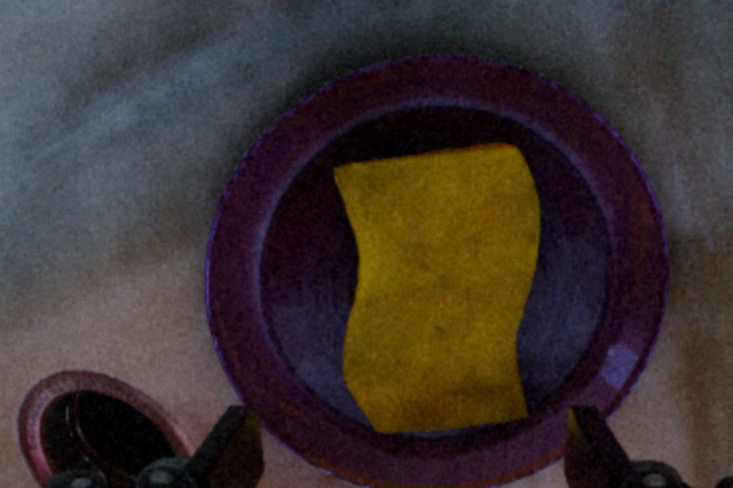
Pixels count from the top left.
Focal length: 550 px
| distance from camera to the yellow sponge at column 416, row 250 | 8 inches |
| the yellow sponge at column 416, row 250_width | 3 inches |
